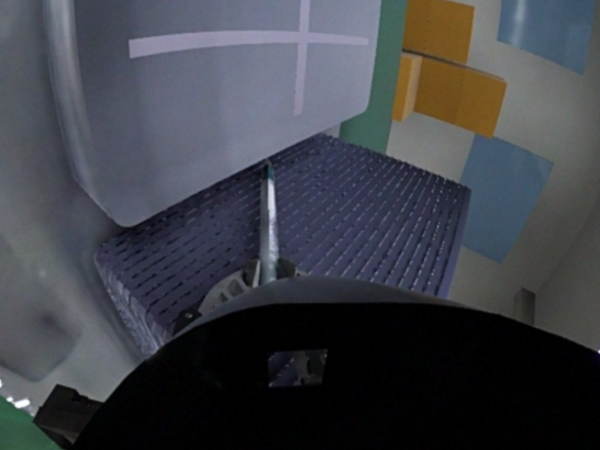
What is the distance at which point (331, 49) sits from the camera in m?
0.219

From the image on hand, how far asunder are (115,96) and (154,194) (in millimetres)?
55

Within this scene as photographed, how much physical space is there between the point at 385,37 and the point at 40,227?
681 millimetres

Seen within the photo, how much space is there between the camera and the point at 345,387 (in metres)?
0.039

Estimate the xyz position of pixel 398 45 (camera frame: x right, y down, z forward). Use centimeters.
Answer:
(26.6, -44.9, 63.8)

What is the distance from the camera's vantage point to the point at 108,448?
0.042ft

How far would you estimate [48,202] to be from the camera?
136mm

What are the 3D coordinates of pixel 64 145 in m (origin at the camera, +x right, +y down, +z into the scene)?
(-0.138, -0.045, 0.131)

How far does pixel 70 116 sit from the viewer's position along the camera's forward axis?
10.3cm

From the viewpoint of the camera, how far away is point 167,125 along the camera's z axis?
4.98 inches

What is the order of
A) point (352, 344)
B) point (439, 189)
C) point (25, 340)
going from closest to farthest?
point (352, 344), point (25, 340), point (439, 189)

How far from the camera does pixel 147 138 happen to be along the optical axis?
12.0cm

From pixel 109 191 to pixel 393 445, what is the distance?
13.4cm

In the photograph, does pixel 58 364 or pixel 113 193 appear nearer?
pixel 113 193

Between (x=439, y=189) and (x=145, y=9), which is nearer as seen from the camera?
(x=145, y=9)

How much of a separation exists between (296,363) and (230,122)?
13.2 centimetres

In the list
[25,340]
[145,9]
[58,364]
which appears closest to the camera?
[145,9]

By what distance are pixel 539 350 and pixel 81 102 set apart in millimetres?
136

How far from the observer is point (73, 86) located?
0.087 m

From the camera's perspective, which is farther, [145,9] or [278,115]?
[278,115]

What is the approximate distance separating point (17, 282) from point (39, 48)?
14.8 cm

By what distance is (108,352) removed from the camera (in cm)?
22.7

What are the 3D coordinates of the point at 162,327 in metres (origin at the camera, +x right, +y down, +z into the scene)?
(-0.075, 0.059, 0.147)
